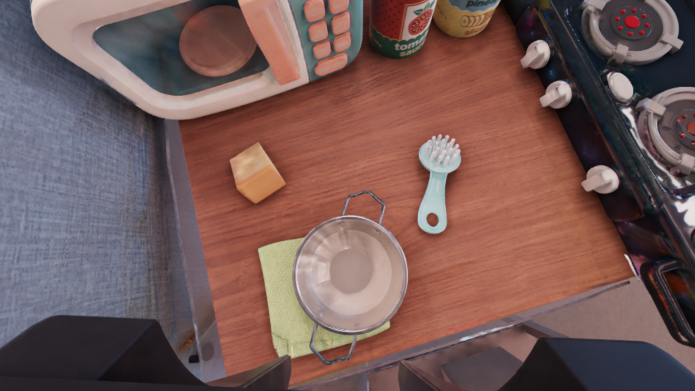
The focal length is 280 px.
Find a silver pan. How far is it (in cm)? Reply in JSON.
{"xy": [341, 262], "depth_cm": 26.8}
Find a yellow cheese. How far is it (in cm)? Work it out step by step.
Location: (255, 161)
Edges: (236, 186), (272, 162)
Apparent size = sqrt((272 - 236)^2 + (186 - 162)^2) = 43 px
Actual size: about 4.1 cm
Depth = focal length * actual size / apparent size = 280 * 4.1 / 43 = 26.7 cm
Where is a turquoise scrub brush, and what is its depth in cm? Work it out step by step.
Location: (430, 153)
Edges: (438, 232), (440, 134)
Apparent size = sqrt((440 - 438)^2 + (232 - 134)^2) = 98 px
Actual size: about 9.6 cm
Depth = focal length * actual size / apparent size = 280 * 9.6 / 98 = 27.4 cm
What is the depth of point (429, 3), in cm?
25.3
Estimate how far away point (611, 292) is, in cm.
91.6
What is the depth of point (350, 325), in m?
0.24
